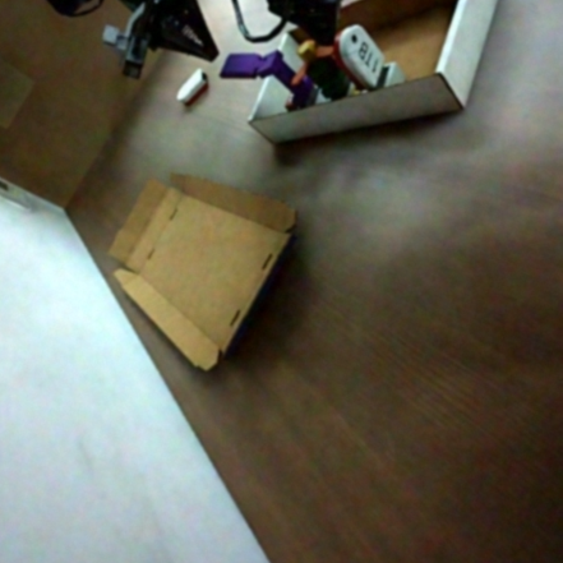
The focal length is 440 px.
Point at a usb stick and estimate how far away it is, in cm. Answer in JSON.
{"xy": [360, 65], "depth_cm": 50.8}
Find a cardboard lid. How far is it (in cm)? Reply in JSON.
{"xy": [222, 262], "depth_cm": 67.7}
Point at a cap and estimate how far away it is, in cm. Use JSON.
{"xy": [194, 84], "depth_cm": 99.2}
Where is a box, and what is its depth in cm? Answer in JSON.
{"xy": [433, 36], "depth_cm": 55.6}
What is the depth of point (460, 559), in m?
0.32
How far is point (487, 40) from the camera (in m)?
0.50
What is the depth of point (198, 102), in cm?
100.3
